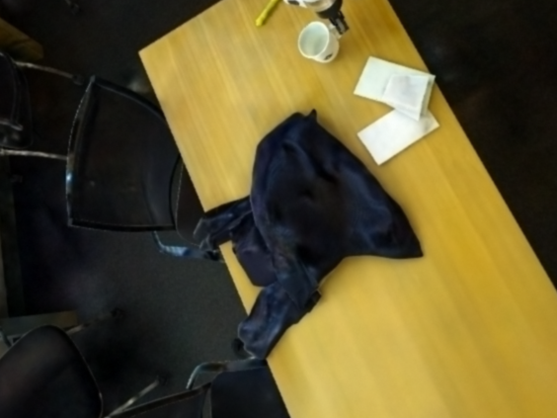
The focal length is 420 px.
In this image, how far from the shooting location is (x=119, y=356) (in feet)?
6.831

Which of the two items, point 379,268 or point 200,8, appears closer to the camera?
point 379,268

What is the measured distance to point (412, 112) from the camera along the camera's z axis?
3.738 feet

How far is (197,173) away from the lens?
1.308 m

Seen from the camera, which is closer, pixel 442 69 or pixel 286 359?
pixel 286 359

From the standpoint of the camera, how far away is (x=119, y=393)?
205.1cm

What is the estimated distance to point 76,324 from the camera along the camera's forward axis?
2158 mm

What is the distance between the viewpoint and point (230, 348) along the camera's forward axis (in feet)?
6.384

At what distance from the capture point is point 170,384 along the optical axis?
1.992 metres

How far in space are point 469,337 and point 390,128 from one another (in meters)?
0.592

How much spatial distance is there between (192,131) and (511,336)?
1070 millimetres

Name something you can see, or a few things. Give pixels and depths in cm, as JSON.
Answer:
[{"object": "white cup", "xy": [309, 43], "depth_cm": 122.2}, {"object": "dark navy jacket", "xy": [305, 170], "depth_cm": 116.0}, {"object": "paper towel", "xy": [410, 90], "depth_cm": 114.9}, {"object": "chair", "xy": [51, 406], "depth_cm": 158.7}]

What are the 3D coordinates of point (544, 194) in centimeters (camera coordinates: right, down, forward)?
(110.1, -5.9, 171.8)

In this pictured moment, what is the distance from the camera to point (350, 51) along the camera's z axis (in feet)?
4.082

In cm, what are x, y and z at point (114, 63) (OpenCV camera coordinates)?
(-91.0, -80.0, 235.7)

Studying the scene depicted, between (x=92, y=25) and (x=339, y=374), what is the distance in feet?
7.676

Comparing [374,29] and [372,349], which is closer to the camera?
[372,349]

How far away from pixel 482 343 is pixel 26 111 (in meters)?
2.180
